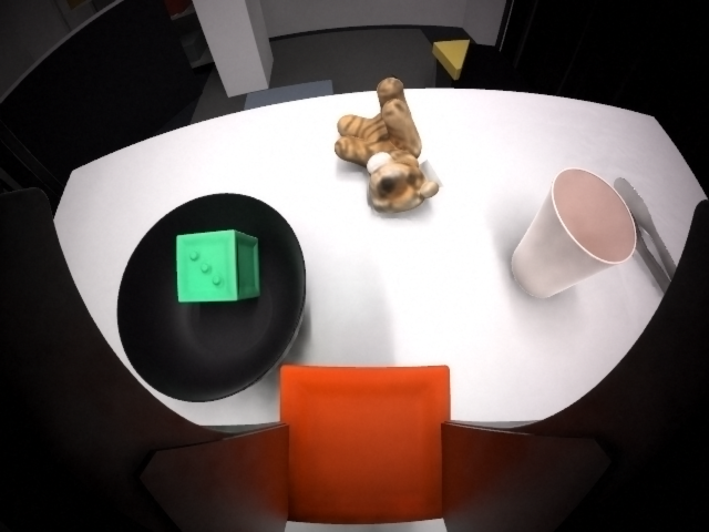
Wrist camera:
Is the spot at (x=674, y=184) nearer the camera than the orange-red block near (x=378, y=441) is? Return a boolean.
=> False
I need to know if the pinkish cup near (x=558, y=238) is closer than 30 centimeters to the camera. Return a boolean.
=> True
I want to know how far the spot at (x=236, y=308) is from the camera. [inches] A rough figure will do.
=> The spot at (x=236, y=308) sits about 11 inches away.
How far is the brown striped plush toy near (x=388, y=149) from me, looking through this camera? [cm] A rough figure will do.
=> Depth: 29 centimeters.
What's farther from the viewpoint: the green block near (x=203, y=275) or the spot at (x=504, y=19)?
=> The more distant is the spot at (x=504, y=19).
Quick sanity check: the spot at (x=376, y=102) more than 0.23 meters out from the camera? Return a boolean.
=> True
